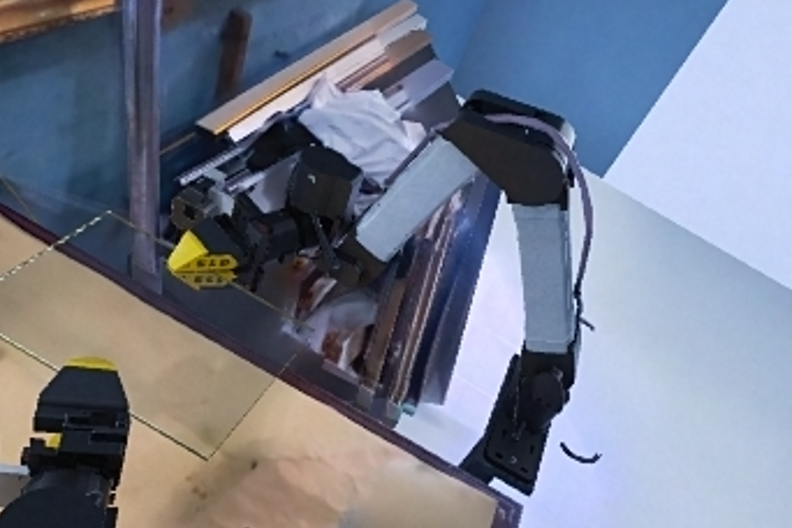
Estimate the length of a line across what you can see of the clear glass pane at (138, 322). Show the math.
Actual size ≈ 25.5 cm
Endpoints: (30, 258), (261, 395)
Apparent size = √((261 - 30)² + (395 - 258)²) = 269 px
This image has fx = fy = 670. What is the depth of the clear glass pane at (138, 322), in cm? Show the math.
Distance = focal length · actual size / apparent size = 670 · 25.5 / 269 = 63.5 cm
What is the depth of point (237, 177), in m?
1.232
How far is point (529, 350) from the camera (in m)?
0.781
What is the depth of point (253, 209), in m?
0.715
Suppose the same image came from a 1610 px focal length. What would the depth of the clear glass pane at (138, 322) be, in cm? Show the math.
Distance = focal length · actual size / apparent size = 1610 · 25.5 / 269 = 152.6 cm
